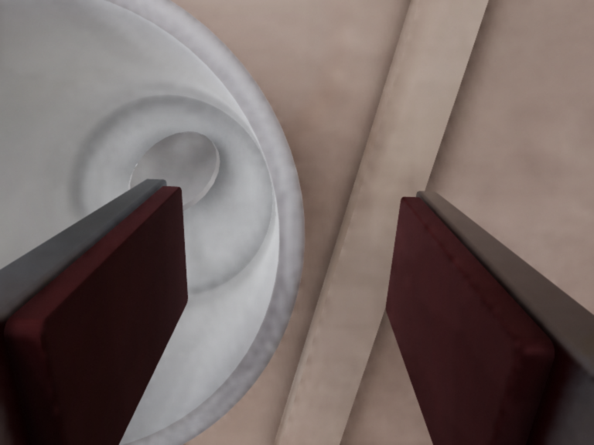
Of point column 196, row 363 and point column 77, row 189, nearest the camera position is point column 196, row 363.
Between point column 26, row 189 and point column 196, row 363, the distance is 79mm.
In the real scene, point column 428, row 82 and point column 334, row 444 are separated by 135mm, point to point.
